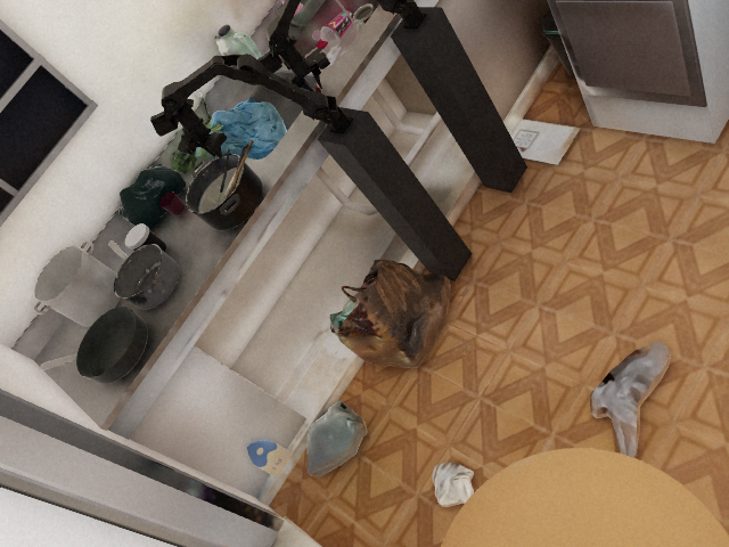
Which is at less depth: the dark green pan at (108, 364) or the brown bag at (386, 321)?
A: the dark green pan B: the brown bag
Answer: A
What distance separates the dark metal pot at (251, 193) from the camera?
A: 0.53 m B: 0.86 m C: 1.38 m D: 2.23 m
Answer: D
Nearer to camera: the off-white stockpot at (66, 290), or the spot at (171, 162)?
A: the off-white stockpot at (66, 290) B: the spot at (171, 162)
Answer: A
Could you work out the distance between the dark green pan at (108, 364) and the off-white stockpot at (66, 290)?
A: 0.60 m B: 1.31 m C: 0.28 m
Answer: C
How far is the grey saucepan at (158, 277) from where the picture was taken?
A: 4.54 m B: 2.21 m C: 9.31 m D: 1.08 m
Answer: B
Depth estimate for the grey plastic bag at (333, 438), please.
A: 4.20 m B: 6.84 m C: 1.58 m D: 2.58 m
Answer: D
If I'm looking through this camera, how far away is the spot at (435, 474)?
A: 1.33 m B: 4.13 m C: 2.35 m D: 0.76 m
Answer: C
